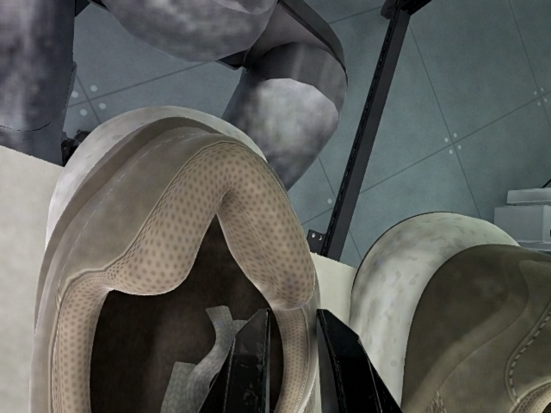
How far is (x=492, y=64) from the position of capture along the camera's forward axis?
1347 mm

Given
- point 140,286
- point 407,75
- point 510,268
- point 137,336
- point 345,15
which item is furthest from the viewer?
point 407,75

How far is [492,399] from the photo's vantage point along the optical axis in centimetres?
13.1

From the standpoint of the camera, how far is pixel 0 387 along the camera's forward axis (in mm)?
149

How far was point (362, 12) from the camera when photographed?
1.149m

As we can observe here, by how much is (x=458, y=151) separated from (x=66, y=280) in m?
1.394

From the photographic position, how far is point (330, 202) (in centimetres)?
108.8

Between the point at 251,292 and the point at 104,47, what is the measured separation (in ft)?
3.074

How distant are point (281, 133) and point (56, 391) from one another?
26.8cm

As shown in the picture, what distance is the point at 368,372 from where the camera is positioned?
0.256 feet

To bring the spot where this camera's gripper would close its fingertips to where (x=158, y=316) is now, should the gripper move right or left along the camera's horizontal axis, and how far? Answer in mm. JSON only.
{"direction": "left", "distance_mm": 44}

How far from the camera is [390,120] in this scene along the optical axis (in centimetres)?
117.5

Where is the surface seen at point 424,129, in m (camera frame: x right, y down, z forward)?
(0.490, -0.254, 1.224)

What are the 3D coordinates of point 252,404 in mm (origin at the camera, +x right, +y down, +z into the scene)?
(-4, 39, 73)

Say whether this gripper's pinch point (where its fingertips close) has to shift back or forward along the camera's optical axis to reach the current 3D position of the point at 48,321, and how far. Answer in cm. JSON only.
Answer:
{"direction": "back", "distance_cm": 4.0}

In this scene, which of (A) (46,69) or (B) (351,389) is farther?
(A) (46,69)

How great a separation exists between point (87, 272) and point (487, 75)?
5.178 ft

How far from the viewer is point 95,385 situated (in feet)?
0.375

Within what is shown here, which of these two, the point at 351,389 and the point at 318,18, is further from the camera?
the point at 318,18

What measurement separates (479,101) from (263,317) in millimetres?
1471

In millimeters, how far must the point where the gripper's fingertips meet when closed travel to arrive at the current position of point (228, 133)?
66

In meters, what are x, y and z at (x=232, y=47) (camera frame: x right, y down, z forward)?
(-0.031, -0.114, 0.266)

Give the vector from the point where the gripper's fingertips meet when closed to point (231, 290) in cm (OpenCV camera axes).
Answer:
(-2.1, -0.3, 1.9)

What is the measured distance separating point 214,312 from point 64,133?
51.9 centimetres

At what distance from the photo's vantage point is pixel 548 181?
1431 millimetres

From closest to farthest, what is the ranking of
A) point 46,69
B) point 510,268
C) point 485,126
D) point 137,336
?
point 137,336
point 510,268
point 46,69
point 485,126

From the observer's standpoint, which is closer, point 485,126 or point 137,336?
point 137,336
